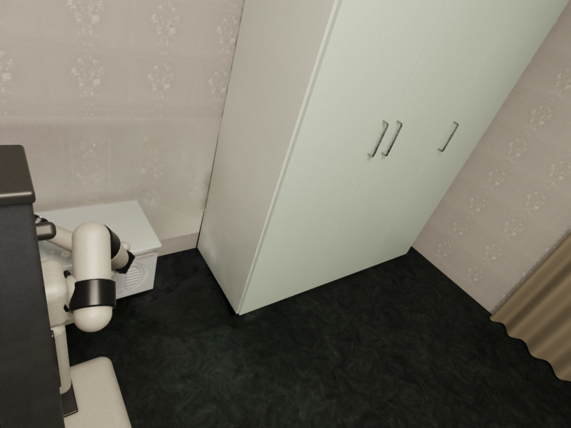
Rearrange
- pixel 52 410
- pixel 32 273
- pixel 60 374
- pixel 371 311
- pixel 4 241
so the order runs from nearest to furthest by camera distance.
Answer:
pixel 4 241 → pixel 32 273 → pixel 52 410 → pixel 60 374 → pixel 371 311

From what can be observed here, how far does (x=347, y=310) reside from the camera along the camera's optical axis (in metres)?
2.133

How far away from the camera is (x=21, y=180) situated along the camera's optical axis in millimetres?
460

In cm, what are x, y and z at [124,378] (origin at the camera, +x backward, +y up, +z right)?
(-147.3, -68.0, -66.4)

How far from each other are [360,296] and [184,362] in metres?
1.152

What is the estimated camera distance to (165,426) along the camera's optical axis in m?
1.375

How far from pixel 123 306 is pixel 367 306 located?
1.385 m

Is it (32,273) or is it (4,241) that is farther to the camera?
(32,273)

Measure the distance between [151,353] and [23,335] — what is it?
1103 mm

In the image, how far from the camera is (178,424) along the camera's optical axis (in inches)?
54.87

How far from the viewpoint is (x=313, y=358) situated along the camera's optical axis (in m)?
1.803

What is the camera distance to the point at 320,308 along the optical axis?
6.843 ft

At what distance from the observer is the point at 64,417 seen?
1.146m

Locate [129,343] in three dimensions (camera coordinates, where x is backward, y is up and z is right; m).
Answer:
(-1.598, -0.578, -0.700)

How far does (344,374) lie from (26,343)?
1.503 meters

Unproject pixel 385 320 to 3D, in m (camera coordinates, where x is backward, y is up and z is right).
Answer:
(-2.154, -0.644, 0.601)

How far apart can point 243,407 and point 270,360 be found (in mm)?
257

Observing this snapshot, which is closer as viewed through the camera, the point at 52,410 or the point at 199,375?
the point at 52,410

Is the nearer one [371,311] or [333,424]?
[333,424]

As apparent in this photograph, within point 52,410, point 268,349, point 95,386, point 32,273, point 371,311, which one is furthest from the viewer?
point 371,311

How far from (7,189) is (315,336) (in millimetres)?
1703

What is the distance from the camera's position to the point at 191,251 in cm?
215.9

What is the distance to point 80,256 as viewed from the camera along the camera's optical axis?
81.8 cm
